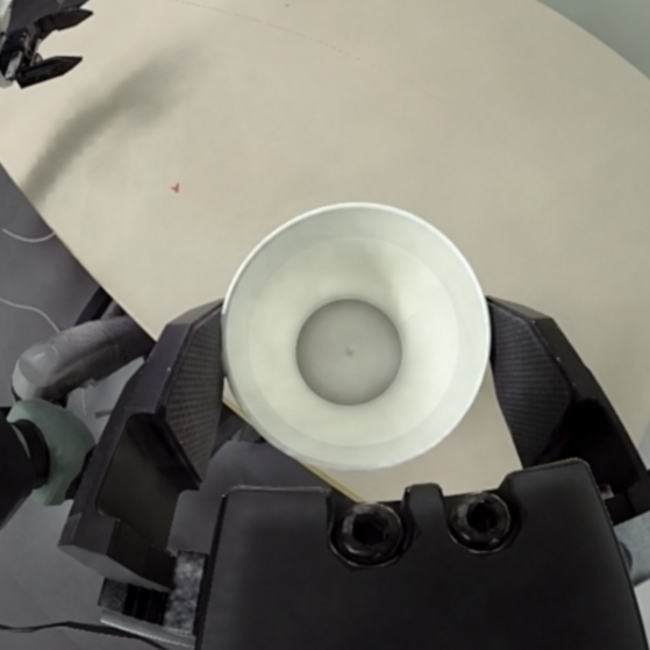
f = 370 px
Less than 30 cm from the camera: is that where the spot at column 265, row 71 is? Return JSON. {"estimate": false}
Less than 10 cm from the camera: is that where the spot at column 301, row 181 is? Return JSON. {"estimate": false}
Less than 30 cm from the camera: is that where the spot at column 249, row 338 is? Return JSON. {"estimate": true}
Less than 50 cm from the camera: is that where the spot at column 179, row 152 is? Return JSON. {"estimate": true}
